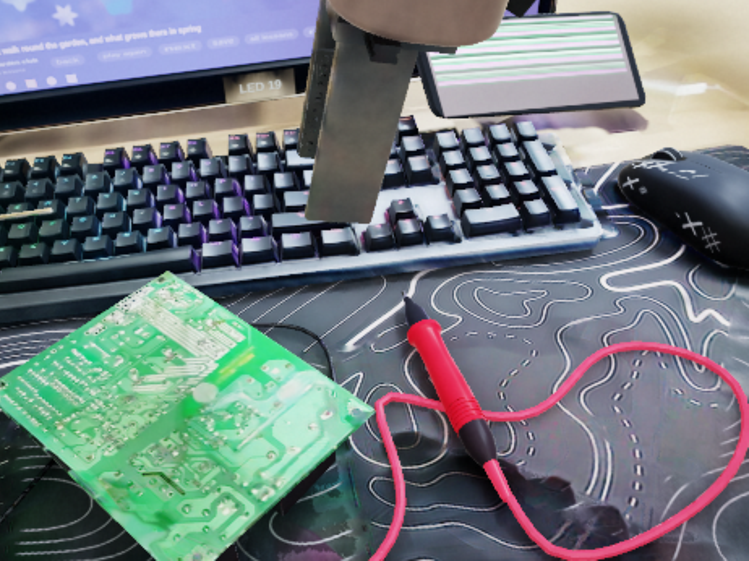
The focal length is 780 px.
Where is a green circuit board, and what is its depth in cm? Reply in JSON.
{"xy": [224, 436], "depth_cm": 34.2}
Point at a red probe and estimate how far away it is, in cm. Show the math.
Location: (454, 398)
Opposite edges: (441, 402), (470, 388)
Span in pixels = √((470 - 441)² + (402 - 388)²) = 32 px
Physical span ≈ 1.7 cm
Depth = focal length × physical span / span in pixels = 780 × 1.7 / 32 = 41.4 cm
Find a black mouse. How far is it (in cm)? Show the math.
Location: (671, 200)
Opposite edges: (677, 236), (710, 156)
Span in pixels = √((710 - 677)² + (236 - 156)²) = 87 px
Physical span ≈ 5.7 cm
Depth = focal length × physical span / span in pixels = 780 × 5.7 / 87 = 51.1 cm
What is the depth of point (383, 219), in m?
0.50
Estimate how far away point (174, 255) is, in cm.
46.5
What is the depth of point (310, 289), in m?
0.48
